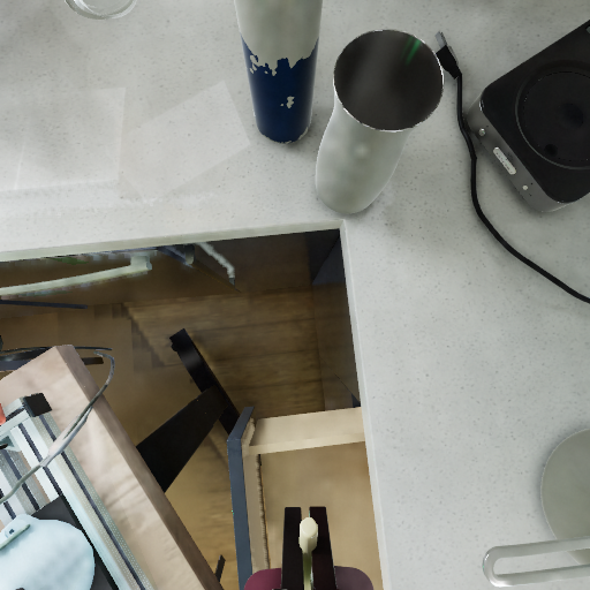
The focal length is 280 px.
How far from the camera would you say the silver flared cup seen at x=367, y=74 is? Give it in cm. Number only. 23.7
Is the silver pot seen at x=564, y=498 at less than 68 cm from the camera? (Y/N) Y
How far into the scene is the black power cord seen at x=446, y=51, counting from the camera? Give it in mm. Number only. 352
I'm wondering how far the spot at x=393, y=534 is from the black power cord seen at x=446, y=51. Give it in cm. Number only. 58.9
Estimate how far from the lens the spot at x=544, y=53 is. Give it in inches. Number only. 13.4
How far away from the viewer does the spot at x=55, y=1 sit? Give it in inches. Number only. 15.0
